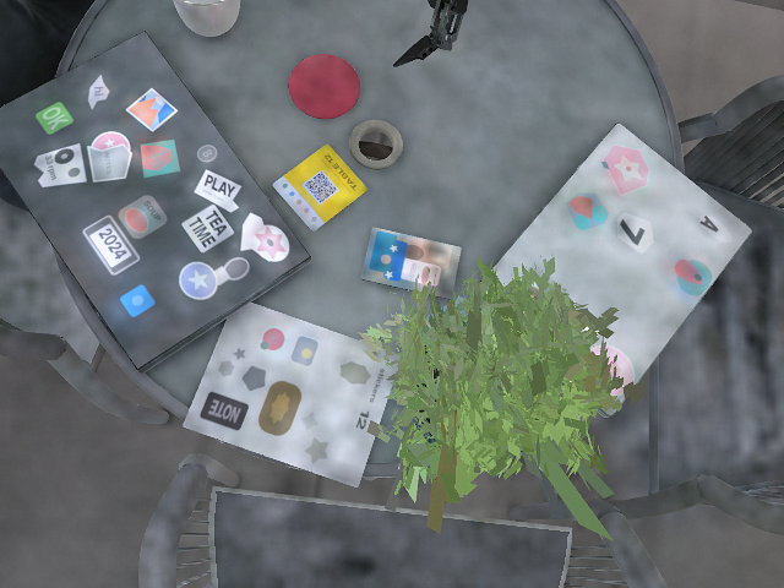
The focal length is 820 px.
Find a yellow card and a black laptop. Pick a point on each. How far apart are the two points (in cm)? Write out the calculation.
Yellow card: pixel (321, 195), depth ≈ 102.4 cm
Black laptop: pixel (159, 208), depth ≈ 97.1 cm
Offset in the image plane ≈ 18.8 cm
Depth offset = 102.4 - 97.1 = 5.3 cm
Straight-line distance = sqrt(offset in the image plane^2 + depth offset^2) = sqrt(18.8^2 + 5.3^2) = 19.5 cm
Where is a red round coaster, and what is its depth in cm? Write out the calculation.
Pixel: (312, 82)
Edge pixels: (288, 86), (359, 86)
Size in the image = 359 - 288 = 71 px
Actual size ≈ 9.2 cm
Depth = focal length * actual size / size in the image = 820 * 9.2 / 71 = 106.3 cm
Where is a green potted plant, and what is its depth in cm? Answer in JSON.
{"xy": [499, 352], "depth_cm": 80.9}
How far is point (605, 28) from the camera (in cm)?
113.1
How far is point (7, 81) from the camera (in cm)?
107.2
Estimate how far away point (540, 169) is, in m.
1.07
